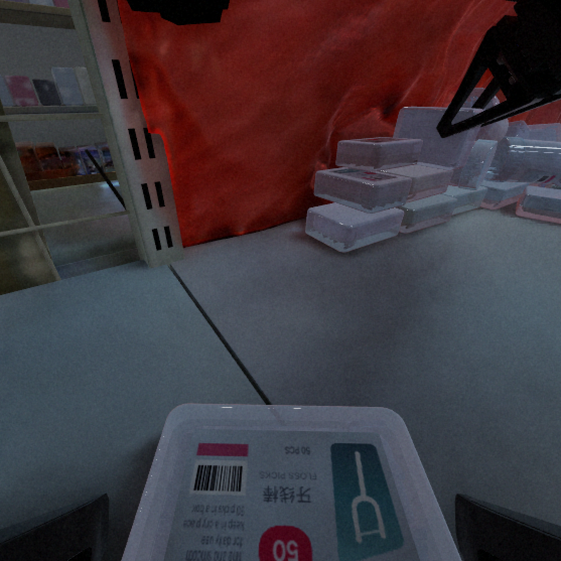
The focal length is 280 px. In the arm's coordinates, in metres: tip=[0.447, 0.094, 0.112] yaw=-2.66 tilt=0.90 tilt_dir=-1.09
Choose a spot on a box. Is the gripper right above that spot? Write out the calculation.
Box: pixel (393, 191)
Going straight down, the gripper lands at: (277, 538)
Offset right in the picture: about 0.115 m
Offset up in the picture: about 0.235 m
Picture right, in the arm's axes = (cos(yaw), sin(yaw)) = (cos(-2.66), sin(-2.66)) = (-0.886, -0.463)
Picture up, in the arm's axes = (-sin(yaw), cos(yaw)) = (0.463, -0.886)
Move = offset right * picture right + offset up * picture up = 0.115 * (-0.886, -0.463) + 0.235 * (0.463, -0.886) = (0.007, -0.261) m
Target = tip + move = (0.447, 0.094) + (0.007, -0.261) = (0.454, -0.167) m
Length of the move = sqrt(0.007^2 + (-0.261)^2) = 0.261 m
Lined up (within 0.02 m)? 0.261 >= 0.02, so no
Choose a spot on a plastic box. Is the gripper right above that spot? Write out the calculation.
Plastic box: pixel (425, 118)
Going straight down, the gripper lands at: (277, 538)
Offset right in the picture: about 0.171 m
Offset up in the picture: about 0.327 m
Picture right, in the arm's axes = (cos(yaw), sin(yaw)) = (cos(-2.66), sin(-2.66)) = (-0.886, -0.463)
Picture up, in the arm's axes = (-sin(yaw), cos(yaw)) = (0.463, -0.886)
Move = offset right * picture right + offset up * picture up = 0.171 * (-0.886, -0.463) + 0.327 * (0.463, -0.886) = (0.000, -0.369) m
Target = tip + move = (0.447, 0.094) + (0.000, -0.369) = (0.447, -0.275) m
Length of the move = sqrt(0.000^2 + (-0.369)^2) = 0.369 m
Lined up (within 0.02 m)? 0.369 >= 0.02, so no
